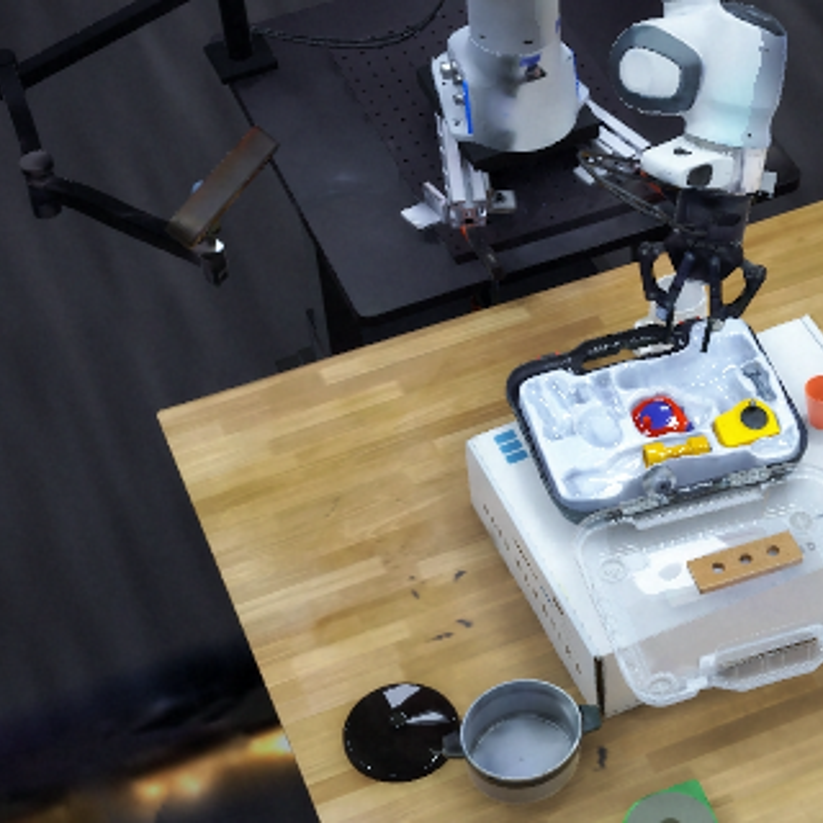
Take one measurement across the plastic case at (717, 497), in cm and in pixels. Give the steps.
Physical size ≈ 26.1 cm
Edge pixels: (573, 557), (800, 463)
Size in pixels = √((800 - 573)² + (557 - 463)²) = 246 px
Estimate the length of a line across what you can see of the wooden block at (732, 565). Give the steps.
Physical size ≈ 11.6 cm
Edge pixels: (692, 578), (797, 546)
Size in pixels = √((797 - 692)² + (578 - 546)²) = 110 px
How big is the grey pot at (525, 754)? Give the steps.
Physical size ≈ 13.0 cm
Edge pixels: (478, 786), (565, 694)
Size in pixels = √((565 - 478)² + (786 - 694)²) = 127 px
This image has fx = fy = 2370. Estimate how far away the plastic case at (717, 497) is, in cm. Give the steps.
Distance = focal length · physical size / size in pixels = 2370 · 26.1 / 246 = 251.5 cm
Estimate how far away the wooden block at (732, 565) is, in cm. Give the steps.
Distance = focal length · physical size / size in pixels = 2370 · 11.6 / 110 = 249.9 cm
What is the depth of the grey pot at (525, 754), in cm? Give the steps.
Distance = focal length · physical size / size in pixels = 2370 · 13.0 / 127 = 242.6 cm
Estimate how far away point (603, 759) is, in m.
2.421
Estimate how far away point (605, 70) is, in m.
3.156
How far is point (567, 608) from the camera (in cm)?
241.2
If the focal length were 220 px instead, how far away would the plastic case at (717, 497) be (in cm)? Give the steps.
Distance = focal length · physical size / size in pixels = 220 · 26.1 / 246 = 23.3 cm
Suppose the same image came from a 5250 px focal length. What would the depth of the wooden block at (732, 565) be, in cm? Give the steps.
Distance = focal length · physical size / size in pixels = 5250 · 11.6 / 110 = 553.6 cm
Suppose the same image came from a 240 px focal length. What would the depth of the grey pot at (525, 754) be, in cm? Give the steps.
Distance = focal length · physical size / size in pixels = 240 · 13.0 / 127 = 24.6 cm
